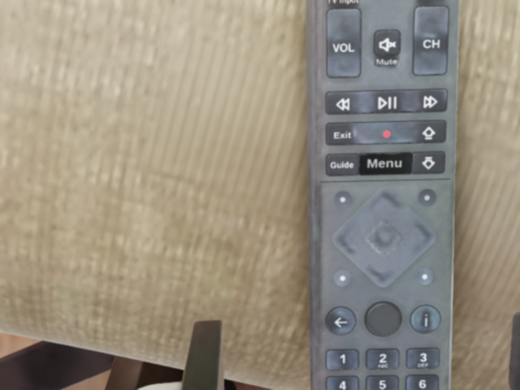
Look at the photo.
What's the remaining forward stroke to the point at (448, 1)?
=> 3.2 centimetres.
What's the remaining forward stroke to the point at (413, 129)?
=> 3.2 centimetres.
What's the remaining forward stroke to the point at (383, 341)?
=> 3.2 centimetres.
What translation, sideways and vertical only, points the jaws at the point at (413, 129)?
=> 2.0 centimetres right, 5.2 centimetres up.
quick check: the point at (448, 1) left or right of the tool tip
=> Right.
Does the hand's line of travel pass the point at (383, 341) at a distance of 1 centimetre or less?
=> No.
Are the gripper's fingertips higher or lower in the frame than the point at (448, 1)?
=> Lower.
